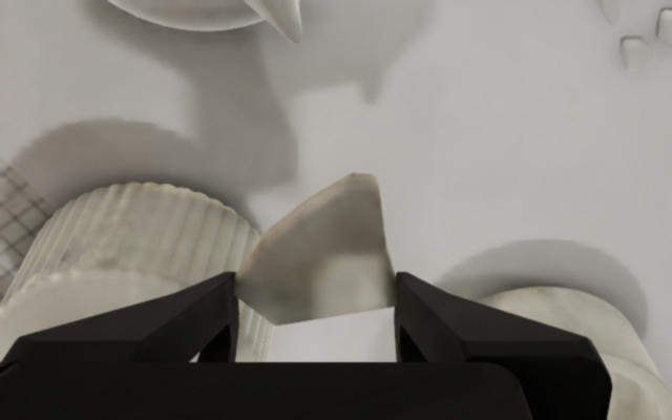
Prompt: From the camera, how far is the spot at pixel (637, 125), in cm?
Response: About 22.0 centimetres from the camera.

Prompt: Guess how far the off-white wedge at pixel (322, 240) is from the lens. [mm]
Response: 166 millimetres or so.

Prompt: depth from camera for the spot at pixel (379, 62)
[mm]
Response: Around 211 millimetres.

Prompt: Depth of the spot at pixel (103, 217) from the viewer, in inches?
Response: 8.5 inches.

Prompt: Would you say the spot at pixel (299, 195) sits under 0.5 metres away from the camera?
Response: Yes

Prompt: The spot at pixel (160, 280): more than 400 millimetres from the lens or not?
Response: No

